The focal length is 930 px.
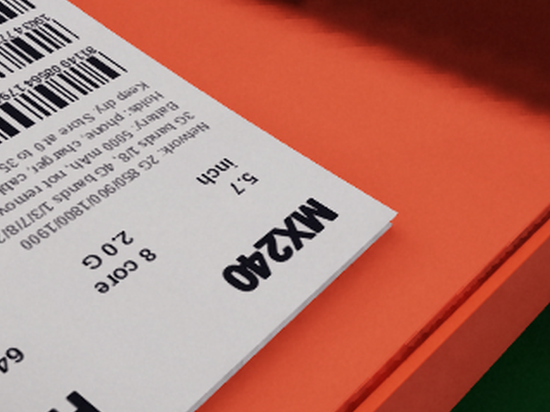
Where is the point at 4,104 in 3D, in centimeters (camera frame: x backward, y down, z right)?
(-11.9, -1.3, -3.5)

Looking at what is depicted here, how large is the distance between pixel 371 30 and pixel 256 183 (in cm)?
4.6

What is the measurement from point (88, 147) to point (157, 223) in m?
0.015

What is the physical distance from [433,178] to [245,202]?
0.029 metres

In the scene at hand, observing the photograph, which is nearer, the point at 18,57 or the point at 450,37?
the point at 18,57

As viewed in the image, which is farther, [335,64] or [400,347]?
[335,64]

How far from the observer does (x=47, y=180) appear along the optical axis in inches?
4.37

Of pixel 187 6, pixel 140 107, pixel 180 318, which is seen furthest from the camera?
pixel 187 6

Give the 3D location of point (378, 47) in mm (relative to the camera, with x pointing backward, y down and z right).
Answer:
(-148, -25, 16)

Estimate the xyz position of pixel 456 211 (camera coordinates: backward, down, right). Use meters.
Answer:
(-0.125, 0.001, 0.024)

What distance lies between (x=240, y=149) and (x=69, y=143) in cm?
2.2

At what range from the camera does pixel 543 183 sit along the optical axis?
0.132m

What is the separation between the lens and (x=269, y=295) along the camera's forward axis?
0.104 m

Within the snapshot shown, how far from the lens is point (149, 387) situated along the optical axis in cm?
9.3

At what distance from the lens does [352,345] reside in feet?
0.348

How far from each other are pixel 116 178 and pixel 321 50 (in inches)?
1.81

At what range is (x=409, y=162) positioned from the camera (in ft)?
0.426

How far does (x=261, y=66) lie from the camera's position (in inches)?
5.48

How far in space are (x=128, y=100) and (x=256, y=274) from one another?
0.109 feet

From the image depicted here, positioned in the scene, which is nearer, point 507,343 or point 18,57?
point 18,57

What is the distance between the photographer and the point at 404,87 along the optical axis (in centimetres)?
14.2

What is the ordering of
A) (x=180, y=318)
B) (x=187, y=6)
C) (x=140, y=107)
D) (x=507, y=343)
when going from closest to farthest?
(x=180, y=318), (x=140, y=107), (x=187, y=6), (x=507, y=343)

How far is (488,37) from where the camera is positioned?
0.156m
